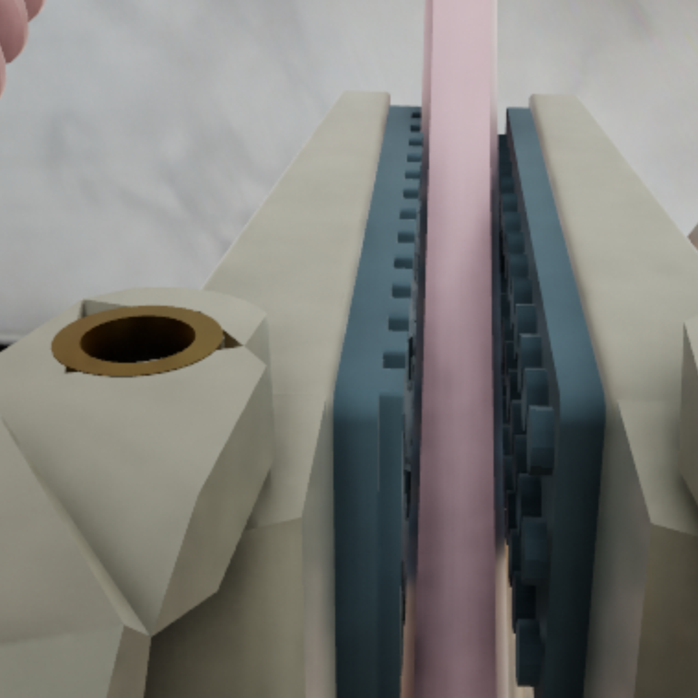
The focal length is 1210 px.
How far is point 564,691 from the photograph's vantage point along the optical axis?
58mm

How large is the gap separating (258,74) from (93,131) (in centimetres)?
13.9

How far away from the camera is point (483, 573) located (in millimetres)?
71

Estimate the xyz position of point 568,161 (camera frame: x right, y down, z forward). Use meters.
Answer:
(0.015, -0.013, 0.082)

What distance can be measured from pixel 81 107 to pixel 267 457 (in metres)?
0.865

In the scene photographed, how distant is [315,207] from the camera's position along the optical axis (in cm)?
7.3

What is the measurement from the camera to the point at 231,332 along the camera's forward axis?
4.4cm

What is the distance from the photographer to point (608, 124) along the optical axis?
2.706ft

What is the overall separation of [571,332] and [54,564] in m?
0.033

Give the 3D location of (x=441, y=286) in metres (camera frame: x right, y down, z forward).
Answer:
(0.006, -0.004, 0.082)

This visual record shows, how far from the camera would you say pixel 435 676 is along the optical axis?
0.067 metres

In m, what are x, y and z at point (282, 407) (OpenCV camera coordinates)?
(-0.003, 0.002, 0.048)

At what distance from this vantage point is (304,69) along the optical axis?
82.0 centimetres

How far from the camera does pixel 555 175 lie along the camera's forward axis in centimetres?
8.0

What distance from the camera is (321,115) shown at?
33.39 inches
